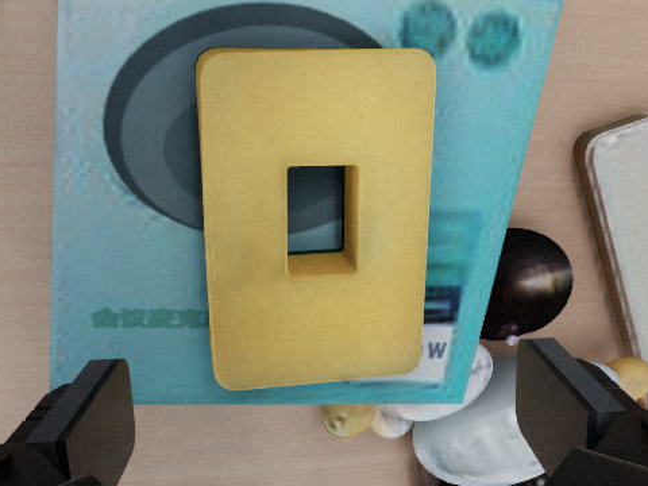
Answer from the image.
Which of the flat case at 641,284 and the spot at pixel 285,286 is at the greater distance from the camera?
the flat case at 641,284
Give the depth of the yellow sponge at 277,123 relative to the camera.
0.180 m
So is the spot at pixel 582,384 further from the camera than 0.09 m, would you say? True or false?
true
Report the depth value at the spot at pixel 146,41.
0.190 m
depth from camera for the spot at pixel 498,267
0.290 m
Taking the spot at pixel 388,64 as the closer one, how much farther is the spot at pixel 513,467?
0.124 m
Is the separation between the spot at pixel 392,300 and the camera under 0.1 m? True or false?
false
